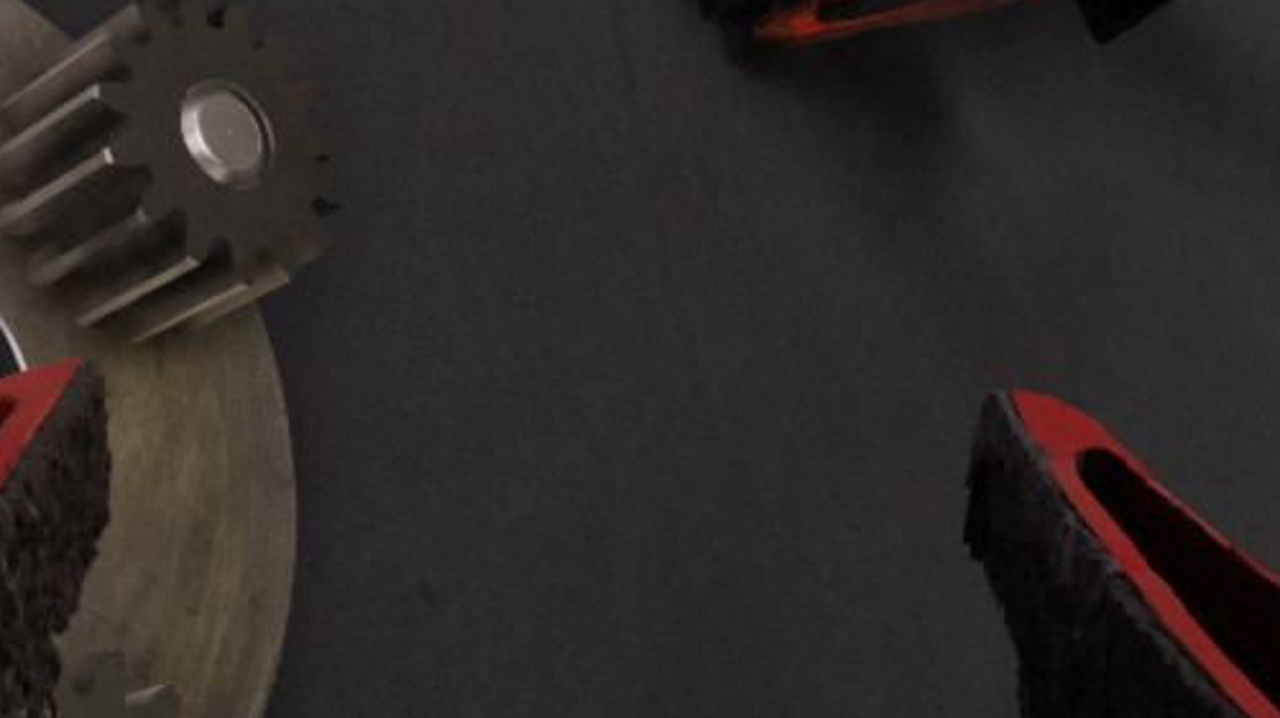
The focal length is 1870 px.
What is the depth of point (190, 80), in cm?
24.8
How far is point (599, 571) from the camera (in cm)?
32.1
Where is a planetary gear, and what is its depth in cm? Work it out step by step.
Location: (157, 205)
Opposite edges: (28, 264), (305, 79)
Apparent size = √((305 - 28)² + (264 - 79)²) = 333 px
True size ≈ 4.6 cm
Distance from the camera = focal length · true size / apparent size = 1870 · 4.6 / 333 = 25.8 cm
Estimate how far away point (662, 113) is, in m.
0.392
